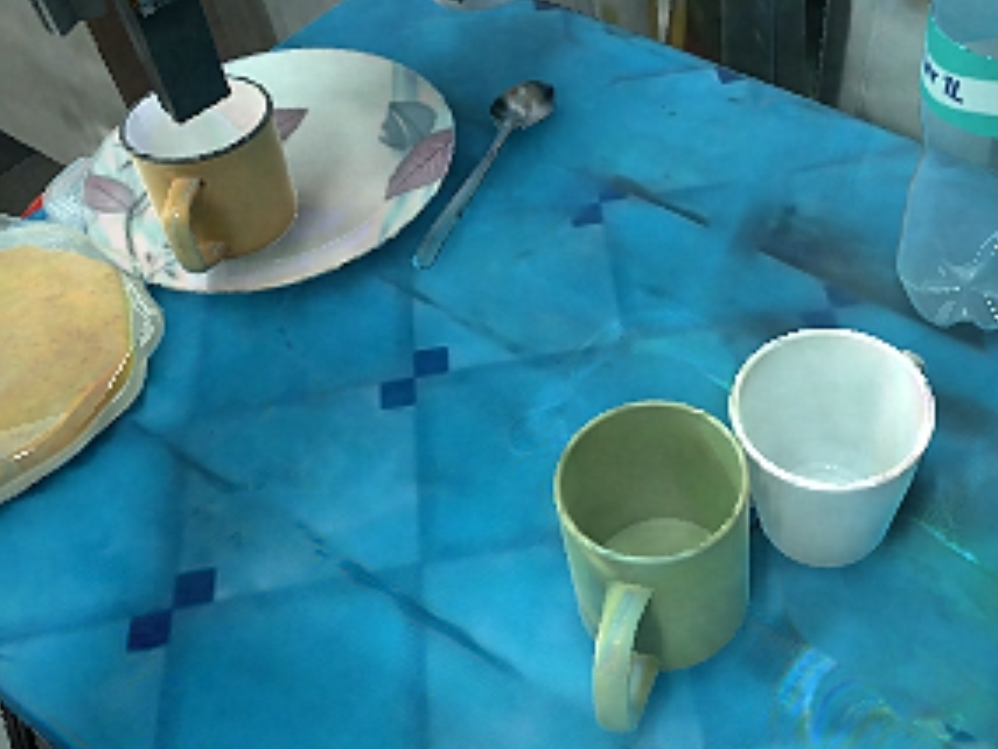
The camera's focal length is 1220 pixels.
If I drew a straight line from the green mug @ x=632, y=484 to the yellow mug @ x=239, y=155, how long would it be? Reply in plain English. Answer: I get 11.7 inches.
Judging by the image, how wide do you think the green mug @ x=632, y=484 is? Reply in plain English. Answer: I'd say 3.0 inches.
How much does the green mug @ x=632, y=484 measure along its longest side? Reply in plain English. Answer: 4.7 inches or so.
